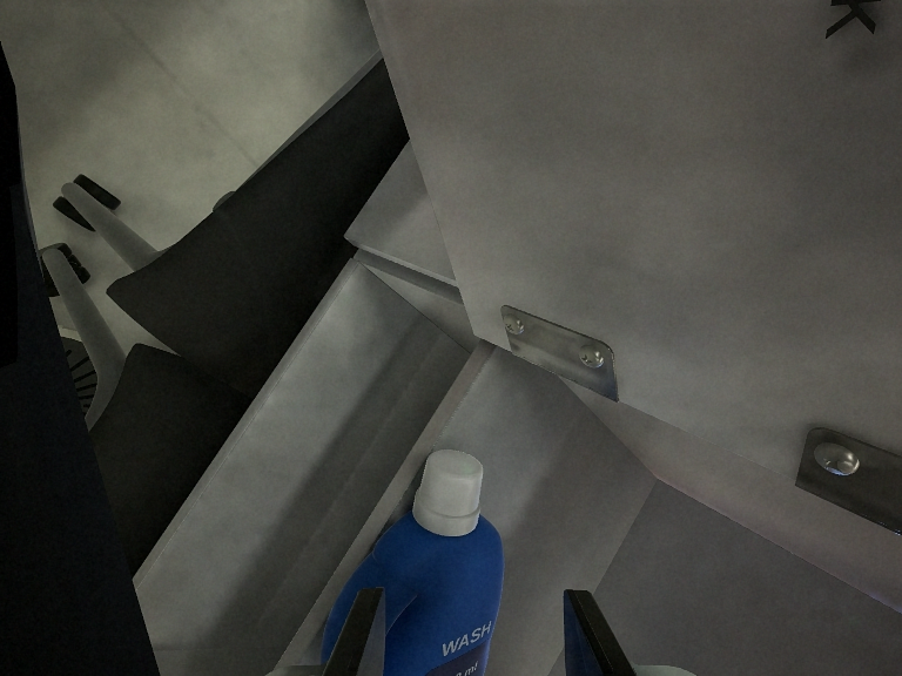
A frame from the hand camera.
**Question:** If the end effector should aim straight at point 211,424, what in-plane move is needed?
**Answer:** 0.164 m left, 0.024 m up.

**Question:** From what the wrist cam shows, up or down to be dead-on point 661,370?
**Answer:** Up.

**Question:** left/right + up/down from the tool axis to point 478,210
**Answer:** 0.002 m right, 0.112 m up.

**Question:** If the hand keeps moving straight where it points, how far until the fingertips are level with point 211,424?
**Answer:** Approximately 0.204 m.

**Question:** Could you tell me how far to the left or right point 661,370 is from the fingers?
**Answer:** 0.052 m right.

